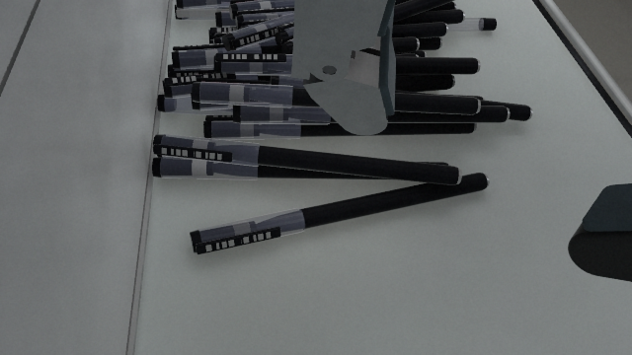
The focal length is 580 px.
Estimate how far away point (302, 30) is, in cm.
14.3
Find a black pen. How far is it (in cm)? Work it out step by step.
Pixel: (379, 200)
Edge pixels: (191, 243), (488, 178)
Size in the image = sqrt((488 - 191)^2 + (243 - 178)^2) = 304 px
Physical size ≈ 14.8 cm
Depth = focal length * physical size / size in the image = 580 * 14.8 / 304 = 28.2 cm
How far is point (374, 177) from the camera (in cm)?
28.2
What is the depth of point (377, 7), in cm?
13.3
